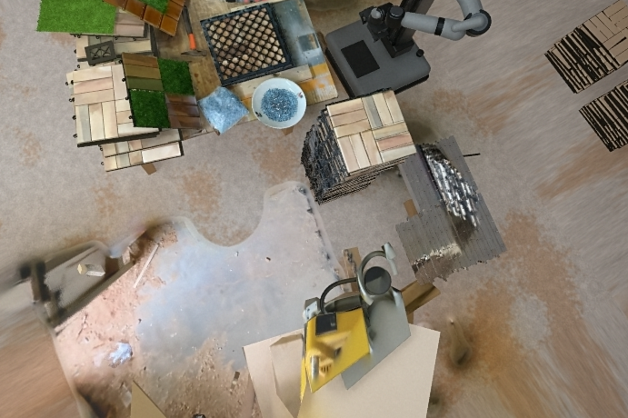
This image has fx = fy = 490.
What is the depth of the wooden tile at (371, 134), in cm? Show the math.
Real size: about 30.9 cm
Edges: (359, 95), (380, 164)
Apparent size = sqrt((380 - 359)^2 + (164 - 95)^2) = 72 px
Distance from the camera = focal length * real size / apparent size = 490 * 30.9 / 72 = 210.3 cm
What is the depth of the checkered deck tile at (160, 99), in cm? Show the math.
Real size: about 29.9 cm
Edges: (153, 56), (166, 128)
Apparent size = sqrt((166 - 153)^2 + (128 - 56)^2) = 73 px
Distance from the camera = focal length * real size / apparent size = 490 * 29.9 / 73 = 200.7 cm
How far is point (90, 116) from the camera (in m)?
1.871
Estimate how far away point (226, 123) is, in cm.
200.6
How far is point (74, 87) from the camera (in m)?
1.900
